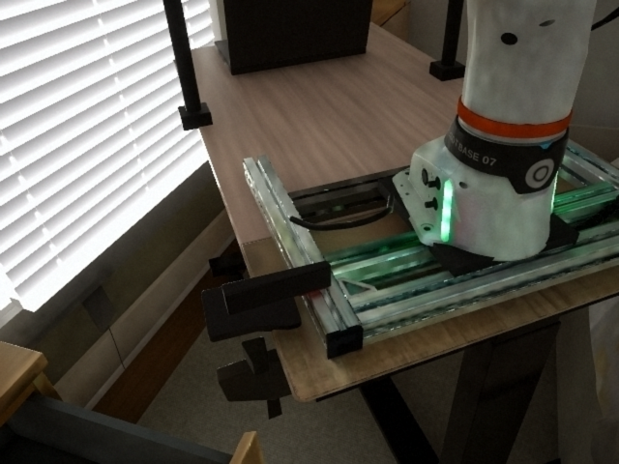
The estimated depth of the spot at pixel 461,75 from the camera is 1.12 meters.
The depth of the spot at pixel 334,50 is 1.25 meters.
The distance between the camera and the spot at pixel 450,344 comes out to 0.53 meters.
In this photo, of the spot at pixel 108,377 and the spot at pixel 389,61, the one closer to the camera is the spot at pixel 389,61.
